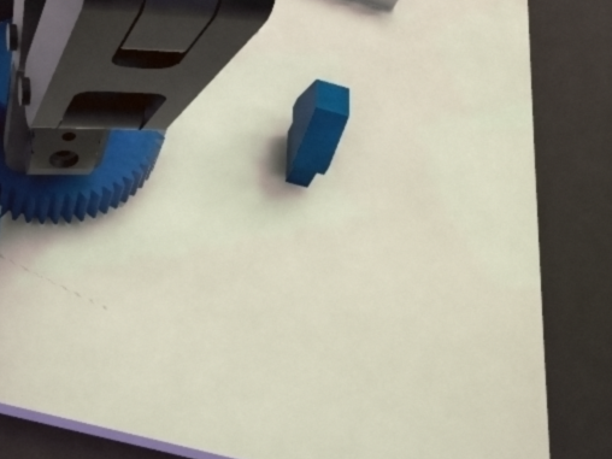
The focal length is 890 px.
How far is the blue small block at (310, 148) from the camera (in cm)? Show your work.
Actual size ≈ 2.9 cm
Endpoints: (300, 185), (329, 83)
Apparent size = √((329 − 300)² + (185 − 83)²) = 106 px
Distance from the camera = focal length × actual size / apparent size = 890 × 2.9 / 106 = 24.3 cm
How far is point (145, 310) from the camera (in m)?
0.211
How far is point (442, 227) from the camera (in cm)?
25.0
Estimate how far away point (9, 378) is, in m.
0.193
